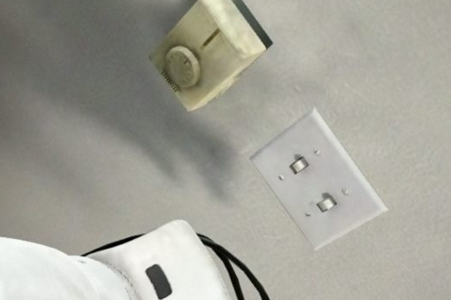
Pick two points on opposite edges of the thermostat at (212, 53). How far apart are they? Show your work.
Actual size ≈ 8.3 cm
Edge pixels: (185, 15), (234, 83)
Size in the image = √((234 − 185)² + (83 − 15)²) = 84 px
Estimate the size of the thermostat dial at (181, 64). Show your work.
Actual size ≈ 3.9 cm
Edge pixels: (171, 49), (194, 84)
Size in the image = √((194 − 171)² + (84 − 49)²) = 42 px
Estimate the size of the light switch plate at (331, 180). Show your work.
Actual size ≈ 11.4 cm
Edge pixels: (281, 133), (351, 230)
Size in the image = √((351 − 281)² + (230 − 133)²) = 120 px
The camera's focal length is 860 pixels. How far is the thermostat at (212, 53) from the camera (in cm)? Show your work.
Distance from the camera = focal length × actual size ÷ size in the image = 860 × 8.3 ÷ 84 = 85.0 cm
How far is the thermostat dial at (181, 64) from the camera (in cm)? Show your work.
Distance from the camera = focal length × actual size ÷ size in the image = 860 × 3.9 ÷ 42 = 79.9 cm
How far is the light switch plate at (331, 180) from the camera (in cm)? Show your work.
Distance from the camera = focal length × actual size ÷ size in the image = 860 × 11.4 ÷ 120 = 81.7 cm
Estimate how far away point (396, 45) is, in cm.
70.1
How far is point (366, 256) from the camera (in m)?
0.826
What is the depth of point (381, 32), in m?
0.705
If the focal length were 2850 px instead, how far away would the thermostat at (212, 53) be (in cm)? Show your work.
Distance from the camera = focal length × actual size ÷ size in the image = 2850 × 8.3 ÷ 84 = 281.6 cm
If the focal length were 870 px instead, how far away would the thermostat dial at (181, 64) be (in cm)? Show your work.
Distance from the camera = focal length × actual size ÷ size in the image = 870 × 3.9 ÷ 42 = 80.8 cm
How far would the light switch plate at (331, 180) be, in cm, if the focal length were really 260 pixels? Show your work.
Distance from the camera = focal length × actual size ÷ size in the image = 260 × 11.4 ÷ 120 = 24.7 cm
